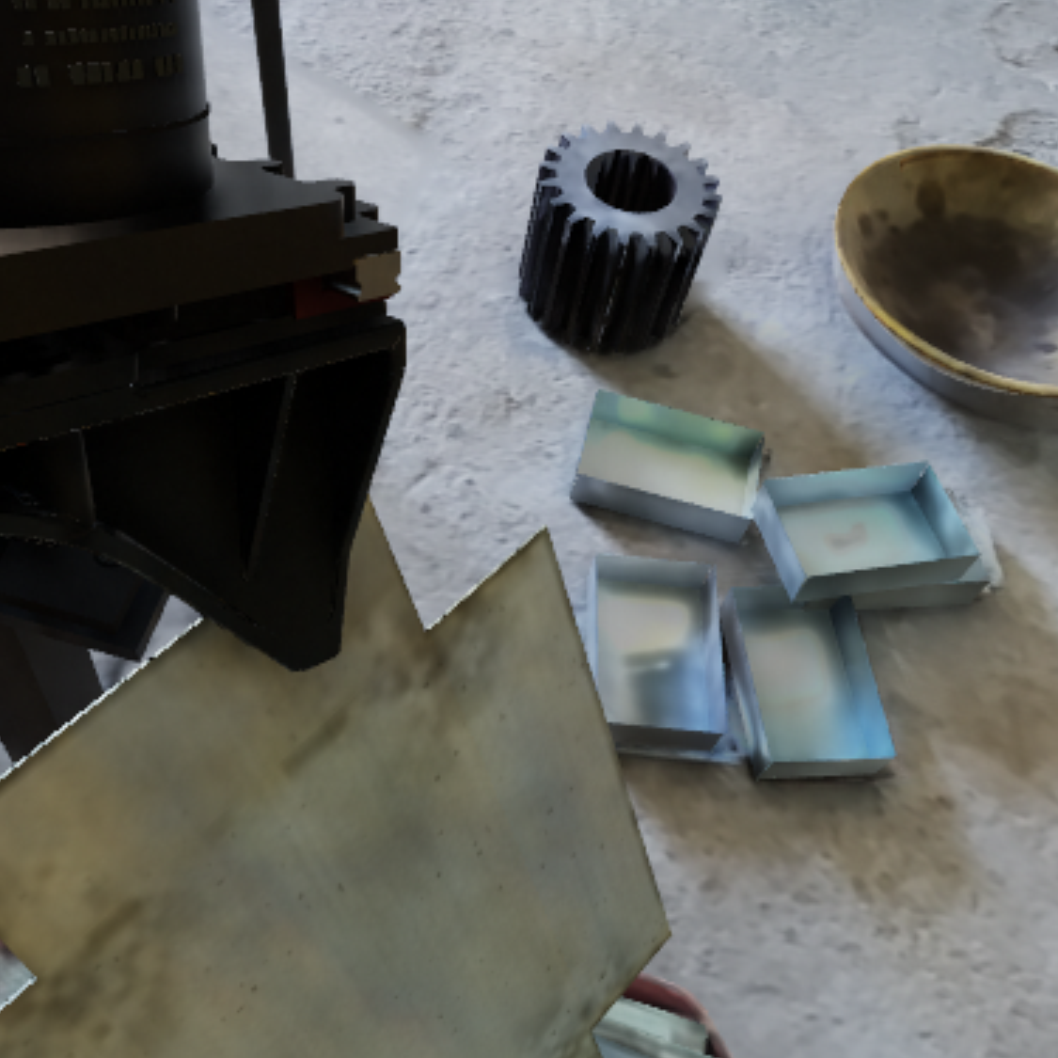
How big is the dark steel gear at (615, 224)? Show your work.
Real span ≈ 22.7 cm
Edges: (579, 335), (645, 136)
Span in the image = √((645 − 579)² + (335 − 136)²) = 210 px
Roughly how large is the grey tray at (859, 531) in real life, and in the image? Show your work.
Real span ≈ 20.3 cm
Edges: (764, 543), (958, 516)
Span in the image = √((958 − 764)² + (543 − 516)²) = 196 px
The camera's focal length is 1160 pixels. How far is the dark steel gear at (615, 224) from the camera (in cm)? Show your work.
Depth = focal length × real span / span in the image = 1160 × 22.7 / 210 = 125.4 cm
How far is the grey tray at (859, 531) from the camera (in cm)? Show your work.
Depth = focal length × real span / span in the image = 1160 × 20.3 / 196 = 120.1 cm
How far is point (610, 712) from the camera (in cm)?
112.5
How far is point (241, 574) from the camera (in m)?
0.22
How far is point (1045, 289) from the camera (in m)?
1.45
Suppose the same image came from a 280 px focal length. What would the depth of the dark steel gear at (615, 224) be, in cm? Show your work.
Depth = focal length × real span / span in the image = 280 × 22.7 / 210 = 30.3 cm
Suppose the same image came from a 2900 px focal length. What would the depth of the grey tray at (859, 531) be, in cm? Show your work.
Depth = focal length × real span / span in the image = 2900 × 20.3 / 196 = 300.4 cm
